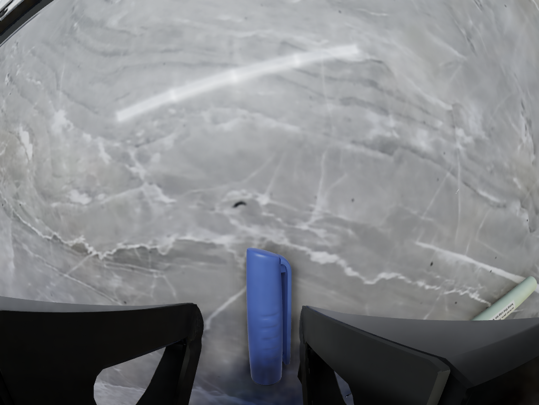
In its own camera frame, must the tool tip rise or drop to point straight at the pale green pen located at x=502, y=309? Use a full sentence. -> Pointing the TCP at the pale green pen located at x=502, y=309 means moving it in the image down.
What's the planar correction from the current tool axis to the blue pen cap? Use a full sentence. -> Lining up the fingers on the blue pen cap means moving them 1.0 centimeters to the right and 1.0 centimeters down.
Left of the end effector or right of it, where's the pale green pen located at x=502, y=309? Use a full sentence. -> Horizontally, the pale green pen located at x=502, y=309 is offset from the gripper to the right.
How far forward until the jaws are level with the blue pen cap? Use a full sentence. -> Along the tool axis, the blue pen cap sits beyond the tool tip by 0.8 centimeters.
